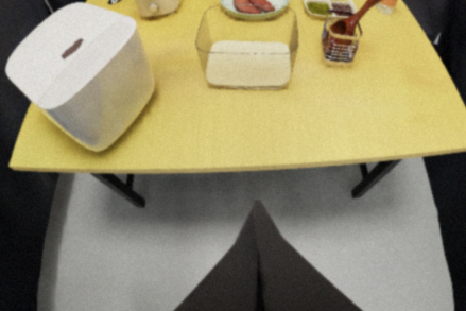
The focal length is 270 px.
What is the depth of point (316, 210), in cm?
117.2
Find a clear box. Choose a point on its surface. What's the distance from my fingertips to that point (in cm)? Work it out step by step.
Where the fingertips would meet: pixel (257, 212), depth ≈ 11.3 cm
Clear box: pixel (234, 73), depth ≈ 53.2 cm
Forward = object depth − fingertip depth = 53.2 − 11.3 = 41.9 cm
Right of the fingertips ≈ -5.7 cm
Down from the fingertips ≈ -14.2 cm
Straight-line distance = √(forward² + right² + down²) = √(41.9² + (-5.7)² + (-14.2)²) = 44.6 cm
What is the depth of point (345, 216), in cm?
115.8
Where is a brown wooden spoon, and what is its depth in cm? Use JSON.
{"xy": [343, 27], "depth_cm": 61.5}
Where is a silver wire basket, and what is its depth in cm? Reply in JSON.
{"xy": [331, 59], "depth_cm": 62.2}
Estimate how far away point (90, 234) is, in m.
1.06
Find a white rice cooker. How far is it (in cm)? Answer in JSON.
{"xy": [104, 63], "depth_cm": 36.9}
